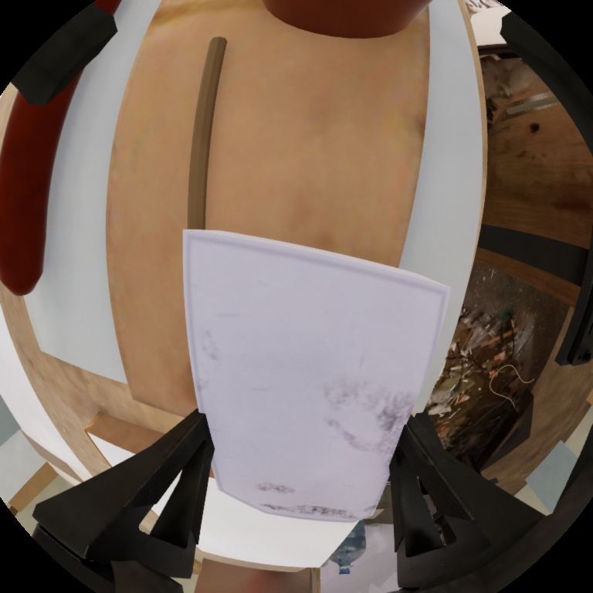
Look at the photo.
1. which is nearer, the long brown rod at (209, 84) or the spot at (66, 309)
The long brown rod at (209, 84)
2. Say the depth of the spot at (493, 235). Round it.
Roughly 30 cm
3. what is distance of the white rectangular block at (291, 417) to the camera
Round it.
Roughly 8 cm
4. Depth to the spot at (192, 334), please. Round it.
Roughly 8 cm
